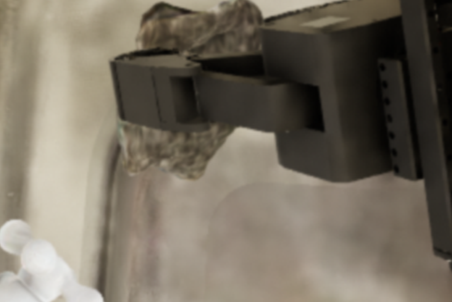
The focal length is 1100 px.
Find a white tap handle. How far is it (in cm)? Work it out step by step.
Location: (46, 273)
Opposite edges: (31, 290), (62, 259)
Apparent size = sqrt((62 - 31)**2 + (290 - 259)**2) = 44 px
Real size ~ 1.6 cm
Depth = focal length * real size / apparent size = 1100 * 1.6 / 44 = 40.0 cm
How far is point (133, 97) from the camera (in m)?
0.455
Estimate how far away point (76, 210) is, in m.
0.612
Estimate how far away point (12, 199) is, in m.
0.607
